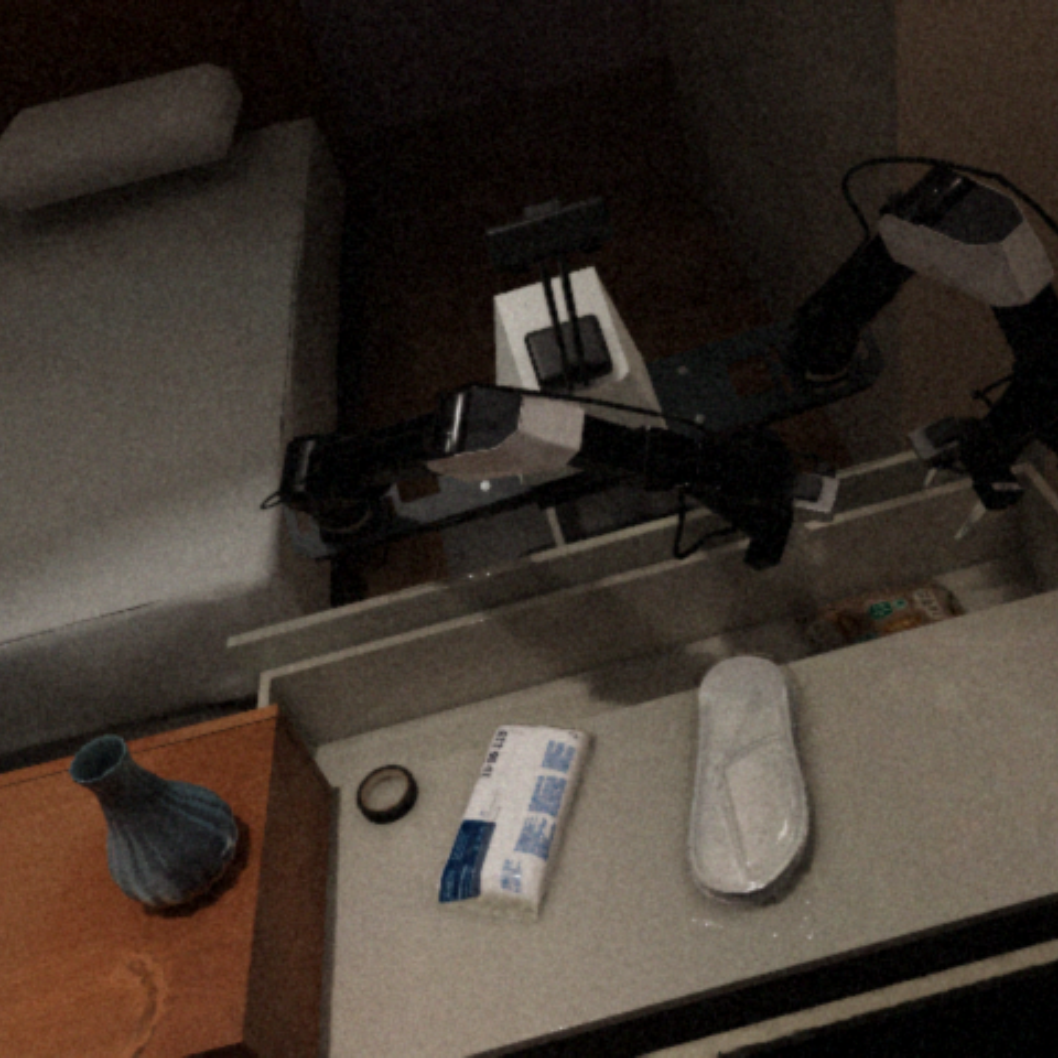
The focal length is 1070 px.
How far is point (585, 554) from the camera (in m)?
1.363
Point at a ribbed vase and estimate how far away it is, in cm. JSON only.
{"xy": [142, 812], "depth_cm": 85.1}
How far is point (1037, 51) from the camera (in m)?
1.499
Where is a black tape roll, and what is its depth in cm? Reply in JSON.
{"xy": [406, 774], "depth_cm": 112.5}
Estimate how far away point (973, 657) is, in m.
1.123
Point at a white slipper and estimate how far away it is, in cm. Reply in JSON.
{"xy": [739, 847], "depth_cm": 96.4}
